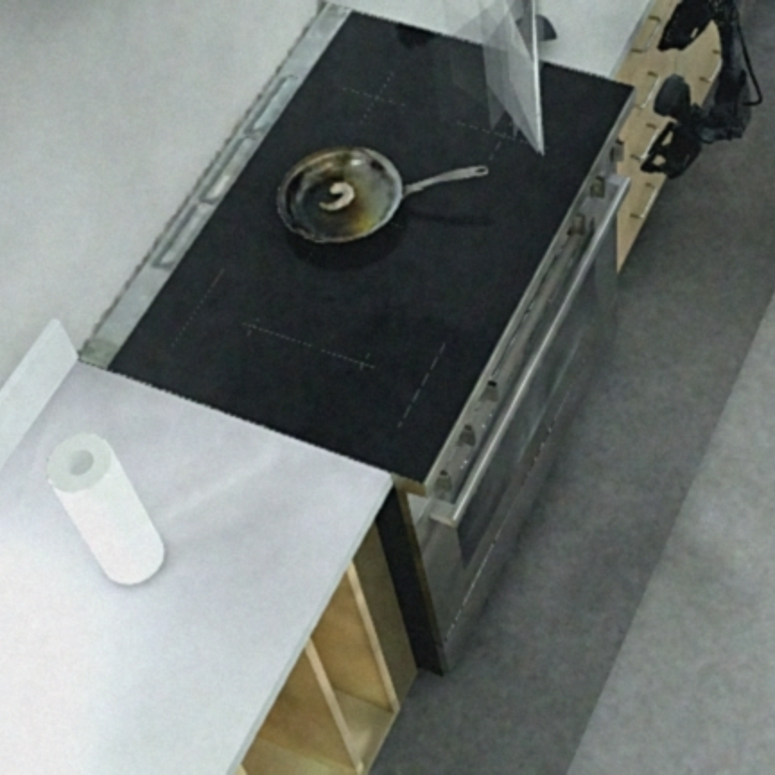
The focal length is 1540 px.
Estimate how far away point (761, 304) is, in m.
3.517
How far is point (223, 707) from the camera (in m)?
2.187
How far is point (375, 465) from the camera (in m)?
2.385
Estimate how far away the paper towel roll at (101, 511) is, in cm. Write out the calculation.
Actual size ≈ 9.2 cm
Opposite edges: (77, 527), (134, 491)
Size in the image = √((134 − 77)² + (527 − 491)²) = 67 px
Depth = focal length × actual size / size in the image = 1540 × 9.2 / 67 = 211.5 cm
